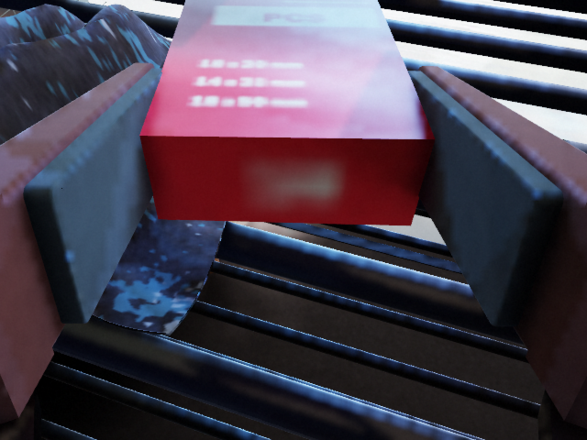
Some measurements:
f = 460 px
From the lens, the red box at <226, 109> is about 8.6 cm away.
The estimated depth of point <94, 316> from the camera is 12.9 cm.
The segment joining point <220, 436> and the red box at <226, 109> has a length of 32.5 cm.
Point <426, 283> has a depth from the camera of 14.5 cm.
